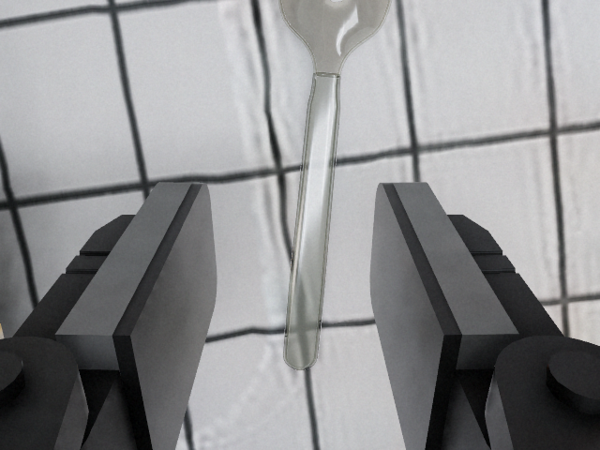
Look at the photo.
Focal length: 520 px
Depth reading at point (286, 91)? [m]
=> 0.141 m.
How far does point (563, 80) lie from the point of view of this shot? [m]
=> 0.139 m.
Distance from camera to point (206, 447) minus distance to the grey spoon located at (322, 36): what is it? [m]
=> 0.022 m.
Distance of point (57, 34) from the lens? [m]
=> 0.139 m.
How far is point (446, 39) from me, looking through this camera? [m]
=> 0.138 m.
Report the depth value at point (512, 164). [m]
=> 0.142 m.
